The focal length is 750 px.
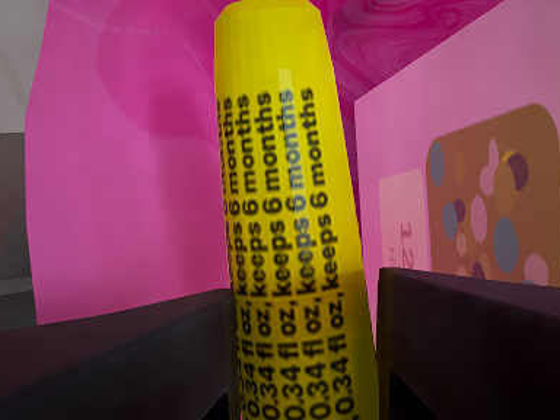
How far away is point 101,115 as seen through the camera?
0.11m

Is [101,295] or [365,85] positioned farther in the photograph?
[365,85]

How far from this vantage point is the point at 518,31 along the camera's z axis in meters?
0.11

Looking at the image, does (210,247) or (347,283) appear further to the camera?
(210,247)

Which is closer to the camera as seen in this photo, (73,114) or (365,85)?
(73,114)

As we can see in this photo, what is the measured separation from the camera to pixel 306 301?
0.08m

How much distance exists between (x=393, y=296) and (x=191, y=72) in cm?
8.5

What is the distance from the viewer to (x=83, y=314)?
0.314ft

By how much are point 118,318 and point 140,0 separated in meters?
0.07

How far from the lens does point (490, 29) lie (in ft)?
0.38

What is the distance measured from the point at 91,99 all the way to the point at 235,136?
0.103 feet

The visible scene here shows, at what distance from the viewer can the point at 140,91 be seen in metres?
0.12

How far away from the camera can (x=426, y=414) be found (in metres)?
0.08

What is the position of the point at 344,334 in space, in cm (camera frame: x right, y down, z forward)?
(0.7, 1.4, 8.3)

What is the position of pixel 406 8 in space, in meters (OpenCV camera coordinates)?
(0.034, -0.055, 0.203)

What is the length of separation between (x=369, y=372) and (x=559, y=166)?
3.9 cm

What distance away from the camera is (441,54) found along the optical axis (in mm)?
137

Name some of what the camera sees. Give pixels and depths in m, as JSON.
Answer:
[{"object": "yellow tube", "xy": [318, 282], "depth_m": 0.082}]
